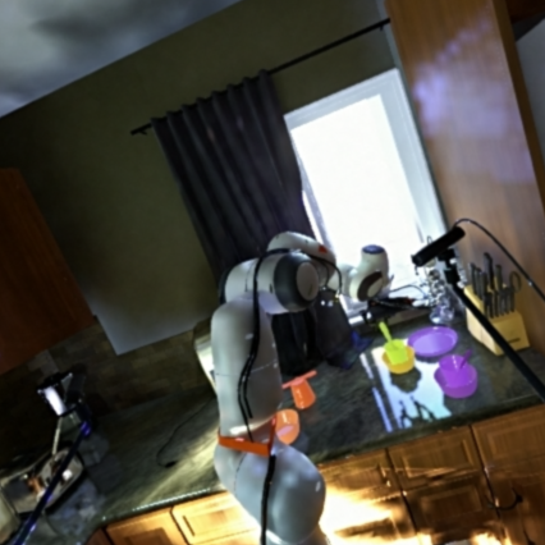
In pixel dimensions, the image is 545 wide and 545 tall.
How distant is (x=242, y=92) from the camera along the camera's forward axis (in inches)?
48.28

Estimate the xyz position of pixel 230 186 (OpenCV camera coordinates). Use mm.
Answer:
(-169, -384, 1309)

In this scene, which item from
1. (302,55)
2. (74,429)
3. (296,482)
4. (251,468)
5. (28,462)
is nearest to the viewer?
(296,482)

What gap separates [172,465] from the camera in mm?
1115

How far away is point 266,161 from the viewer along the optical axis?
126.8 cm

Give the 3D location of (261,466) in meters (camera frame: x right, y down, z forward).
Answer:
(-0.011, 0.297, 0.490)

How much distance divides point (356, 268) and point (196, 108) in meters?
0.980

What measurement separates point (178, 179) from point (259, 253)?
18.48 inches

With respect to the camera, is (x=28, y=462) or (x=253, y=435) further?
(x=28, y=462)

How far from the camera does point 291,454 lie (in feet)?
1.621

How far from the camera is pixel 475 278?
0.877 m

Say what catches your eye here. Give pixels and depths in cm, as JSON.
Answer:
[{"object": "purple plate", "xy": [444, 337], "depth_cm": 111.3}, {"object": "purple cup", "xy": [453, 375], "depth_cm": 81.9}, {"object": "dark curtain", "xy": [255, 156], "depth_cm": 125.6}]

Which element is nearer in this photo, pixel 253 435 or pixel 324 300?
pixel 253 435

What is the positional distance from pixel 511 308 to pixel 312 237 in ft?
2.470

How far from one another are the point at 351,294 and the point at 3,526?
1.355 meters

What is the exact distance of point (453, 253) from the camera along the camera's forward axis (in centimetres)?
59.2

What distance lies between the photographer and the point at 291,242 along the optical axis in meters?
0.616

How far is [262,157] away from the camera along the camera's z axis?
4.147 ft
